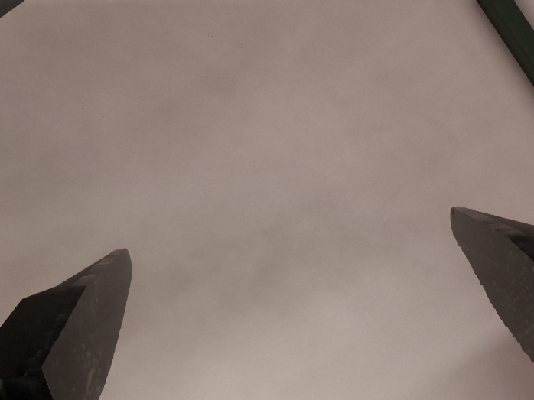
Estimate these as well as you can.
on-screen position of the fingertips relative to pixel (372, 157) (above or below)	below
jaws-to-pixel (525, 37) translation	right: 0.09 meters, then up: 0.05 meters, then forward: 0.06 meters
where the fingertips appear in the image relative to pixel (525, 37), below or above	below
